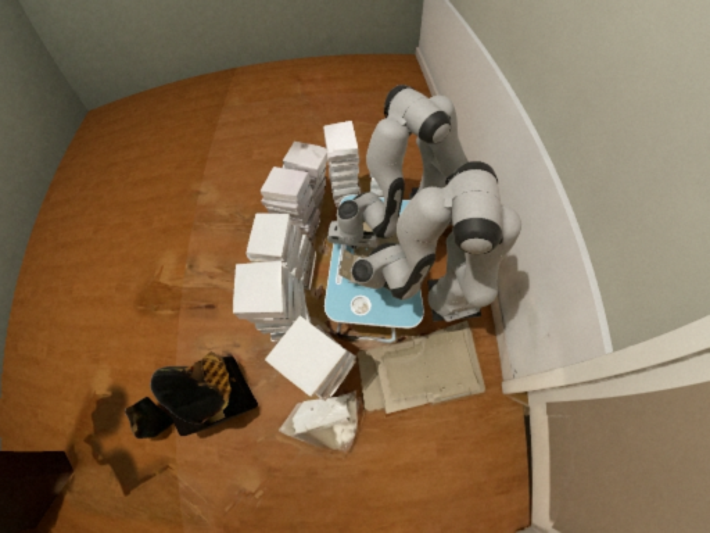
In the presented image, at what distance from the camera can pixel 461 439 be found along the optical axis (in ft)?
4.127

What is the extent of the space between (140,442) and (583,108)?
2.293 m

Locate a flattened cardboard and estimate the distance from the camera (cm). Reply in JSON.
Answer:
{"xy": [412, 401], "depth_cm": 130.9}

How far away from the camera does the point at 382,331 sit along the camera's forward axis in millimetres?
1466

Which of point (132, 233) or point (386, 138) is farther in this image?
point (132, 233)

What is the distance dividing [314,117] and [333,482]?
7.014 feet

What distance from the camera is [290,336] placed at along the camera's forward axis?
103.1 centimetres

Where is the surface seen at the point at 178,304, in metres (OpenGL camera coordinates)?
(-0.931, -0.201, -1.518)

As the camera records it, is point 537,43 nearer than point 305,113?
Yes

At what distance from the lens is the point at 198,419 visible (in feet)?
3.347

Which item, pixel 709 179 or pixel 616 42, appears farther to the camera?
pixel 616 42

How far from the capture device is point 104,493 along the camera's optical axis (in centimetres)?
107.7

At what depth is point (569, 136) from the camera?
0.805 metres

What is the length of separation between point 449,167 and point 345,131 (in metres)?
0.471

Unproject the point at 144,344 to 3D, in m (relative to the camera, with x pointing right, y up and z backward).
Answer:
(-1.116, -0.416, -1.428)

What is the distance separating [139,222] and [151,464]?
1.427m

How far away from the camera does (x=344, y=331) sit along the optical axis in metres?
1.468

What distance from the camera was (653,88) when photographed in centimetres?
42.6
